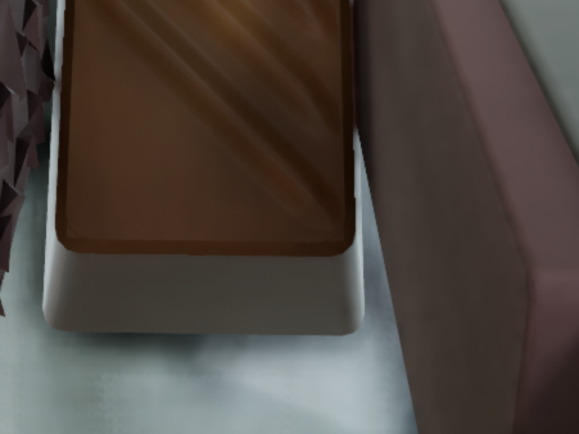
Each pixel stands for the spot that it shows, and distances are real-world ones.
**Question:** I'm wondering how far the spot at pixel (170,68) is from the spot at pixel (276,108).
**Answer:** 0.7 cm

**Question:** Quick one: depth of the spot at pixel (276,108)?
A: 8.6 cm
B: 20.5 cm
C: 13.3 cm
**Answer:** A: 8.6 cm

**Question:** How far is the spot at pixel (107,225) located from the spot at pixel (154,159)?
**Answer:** 0.5 cm

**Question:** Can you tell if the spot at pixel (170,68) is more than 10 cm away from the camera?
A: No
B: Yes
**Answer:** A: No

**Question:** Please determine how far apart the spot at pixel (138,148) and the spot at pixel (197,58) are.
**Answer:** 0.7 cm

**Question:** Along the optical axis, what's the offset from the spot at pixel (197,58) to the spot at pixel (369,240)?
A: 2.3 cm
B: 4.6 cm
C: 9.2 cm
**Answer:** A: 2.3 cm

